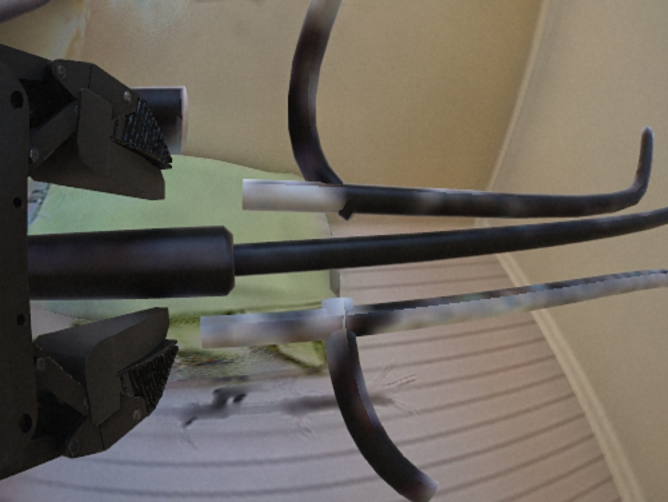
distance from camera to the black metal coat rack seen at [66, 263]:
5.8 inches
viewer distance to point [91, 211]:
51.5 inches
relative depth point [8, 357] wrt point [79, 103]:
-1.6 inches
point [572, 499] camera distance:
49.9 inches
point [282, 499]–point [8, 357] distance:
58.2 inches
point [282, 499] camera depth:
48.3 inches
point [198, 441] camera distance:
52.8 inches
